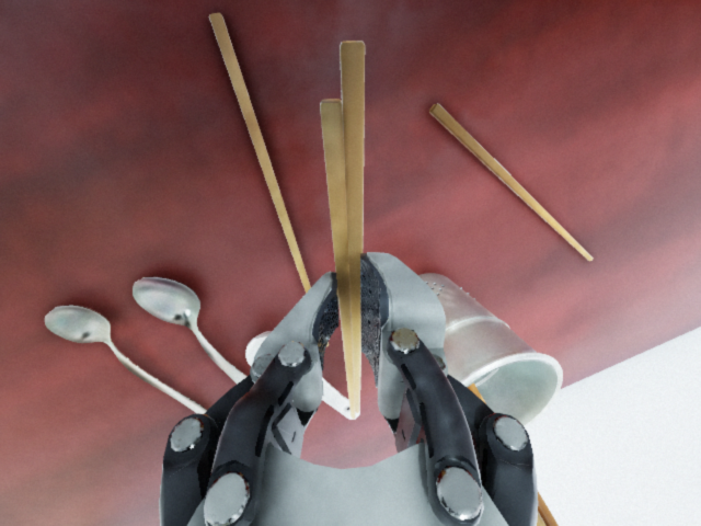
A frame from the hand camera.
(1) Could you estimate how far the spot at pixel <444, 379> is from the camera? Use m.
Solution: Roughly 0.066 metres.
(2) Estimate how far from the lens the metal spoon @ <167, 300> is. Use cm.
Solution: I'd say 20.5 centimetres.
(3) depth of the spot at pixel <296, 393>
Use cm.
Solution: 8.7 centimetres, roughly.
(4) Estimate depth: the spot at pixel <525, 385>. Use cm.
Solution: The spot at pixel <525, 385> sits about 19.3 centimetres away.
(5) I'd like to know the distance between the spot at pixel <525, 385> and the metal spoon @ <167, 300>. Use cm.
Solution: Approximately 26.8 centimetres.
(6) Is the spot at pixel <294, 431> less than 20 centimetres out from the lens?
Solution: Yes.
